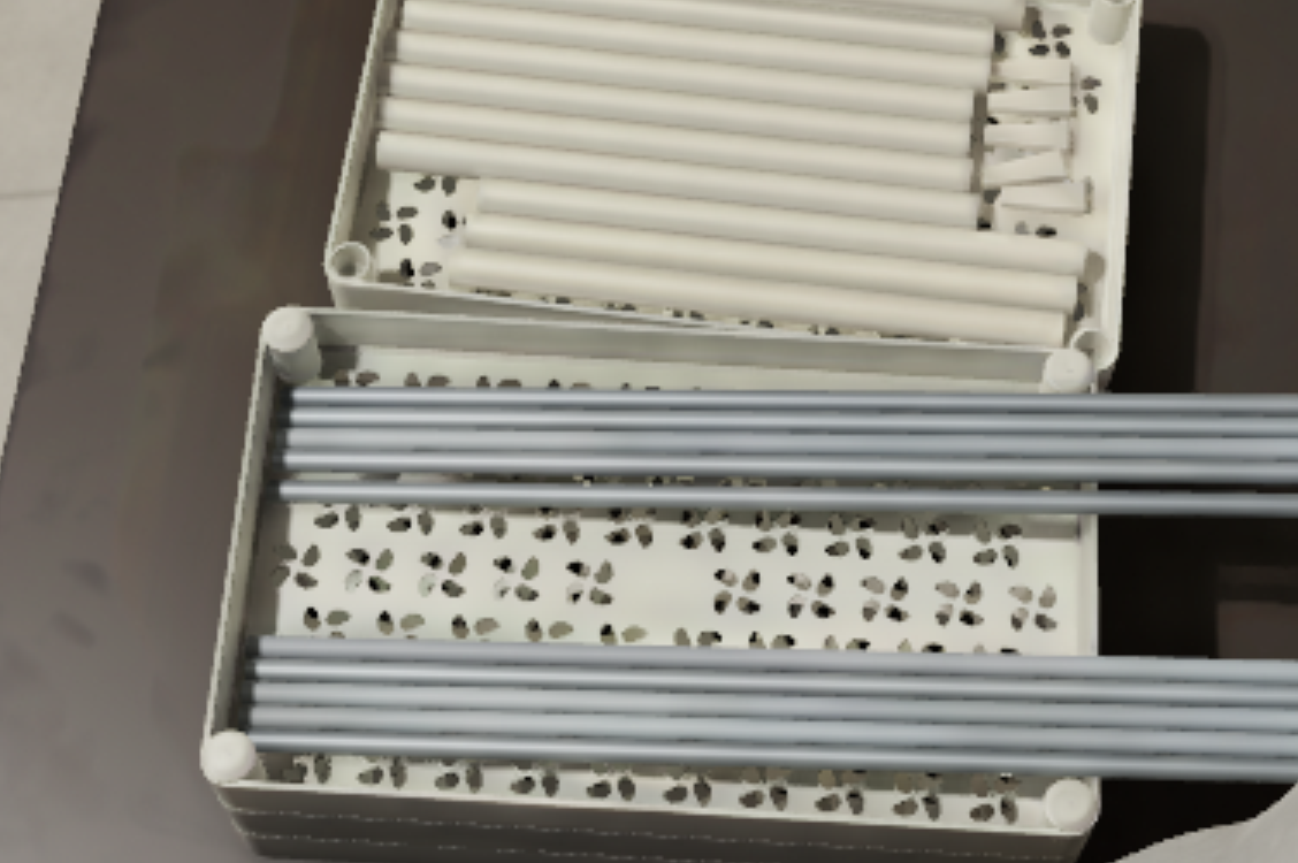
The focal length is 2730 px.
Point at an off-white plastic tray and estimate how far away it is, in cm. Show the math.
Position in the image: (384, 340)
Endpoints: (228, 554), (1097, 605)
Size in pixels = √((1097 - 228)² + (605 - 554)²) = 870 px
Actual size ≈ 32.1 cm
Depth = focal length × actual size / size in pixels = 2730 × 32.1 / 870 = 100.7 cm
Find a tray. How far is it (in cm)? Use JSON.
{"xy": [968, 861], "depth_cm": 97.4}
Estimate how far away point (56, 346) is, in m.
1.128
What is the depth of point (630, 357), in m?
1.042
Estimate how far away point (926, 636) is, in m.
0.998
